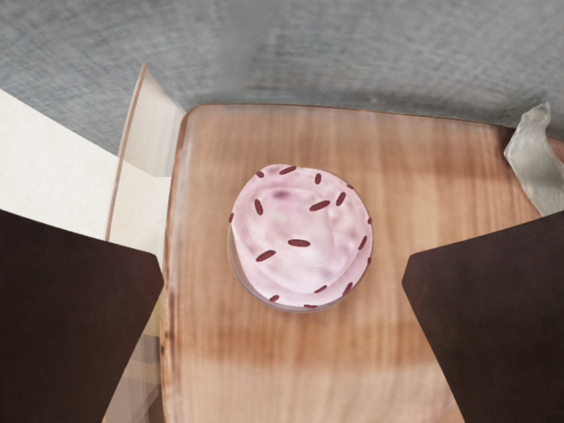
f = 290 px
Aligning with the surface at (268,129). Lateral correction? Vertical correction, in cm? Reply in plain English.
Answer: Move 0.7 cm left and 2.4 cm up.
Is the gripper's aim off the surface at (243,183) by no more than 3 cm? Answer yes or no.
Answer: yes
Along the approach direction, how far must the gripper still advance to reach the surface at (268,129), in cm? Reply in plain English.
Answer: Around 7.2 cm to go.
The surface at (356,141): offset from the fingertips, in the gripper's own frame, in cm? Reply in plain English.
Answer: Move 3.5 cm right, 2.0 cm up and 6.8 cm forward.
